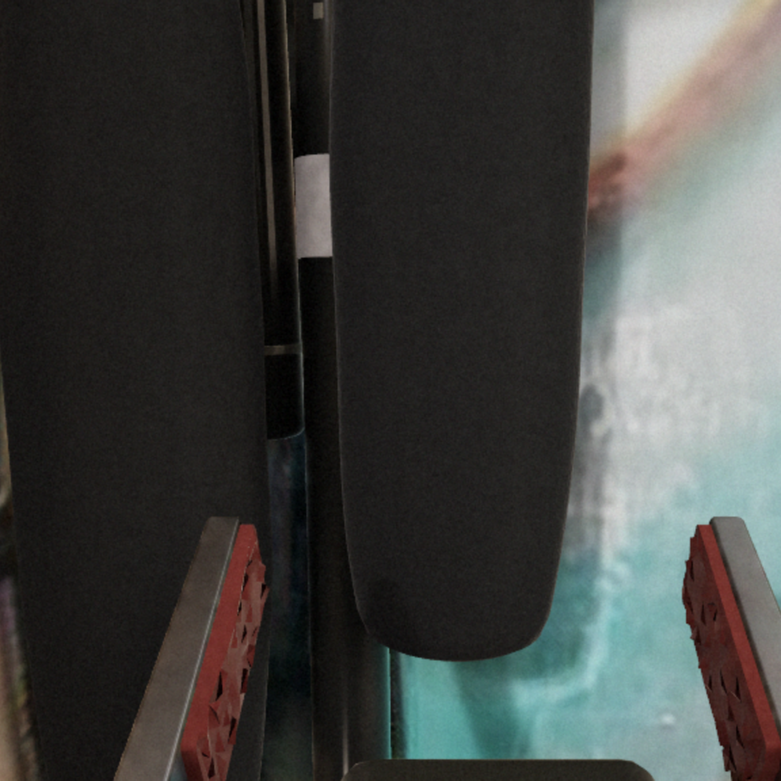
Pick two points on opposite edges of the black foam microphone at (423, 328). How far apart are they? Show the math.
Real size ≈ 5.2 cm
Edge pixels: (336, 326), (581, 332)
Size in pixels = √((581 - 336)² + (332 - 326)²) = 245 px
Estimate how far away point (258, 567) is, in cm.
14.4
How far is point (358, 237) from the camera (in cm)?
18.2
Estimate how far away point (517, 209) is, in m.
0.175
